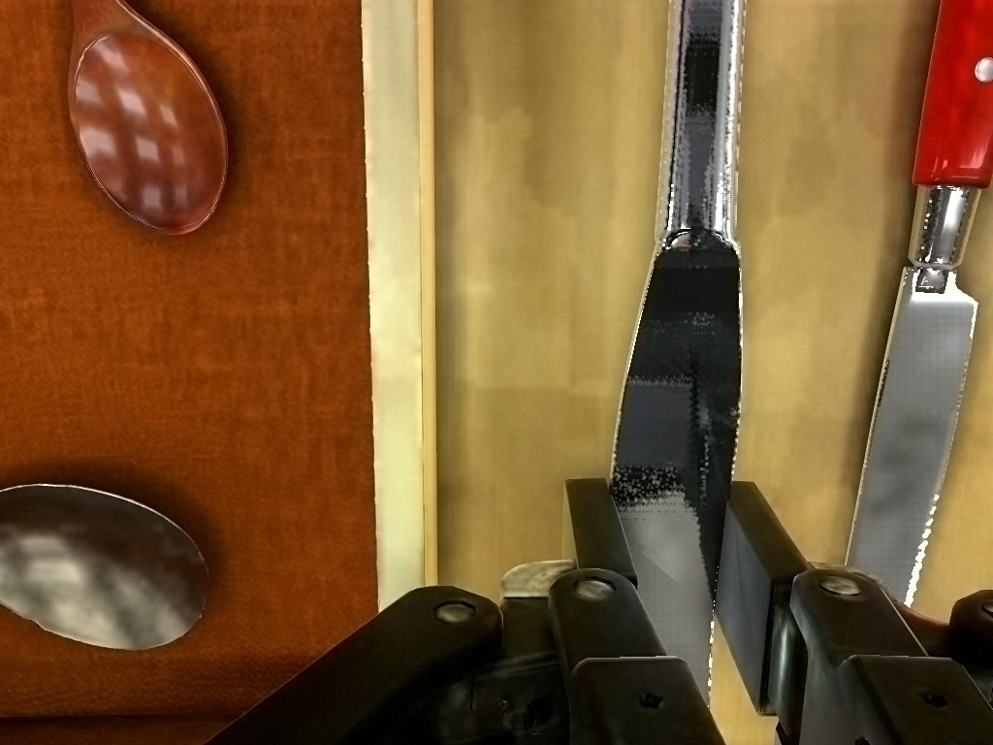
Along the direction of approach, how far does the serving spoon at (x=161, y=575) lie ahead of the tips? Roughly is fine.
0.14 metres
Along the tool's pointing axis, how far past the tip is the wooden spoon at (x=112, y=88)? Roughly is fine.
0.14 metres
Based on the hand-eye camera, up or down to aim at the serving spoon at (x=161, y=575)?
down
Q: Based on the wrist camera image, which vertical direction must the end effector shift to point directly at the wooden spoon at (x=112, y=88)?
up
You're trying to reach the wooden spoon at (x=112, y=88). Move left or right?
left
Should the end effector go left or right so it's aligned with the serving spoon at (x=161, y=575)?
left
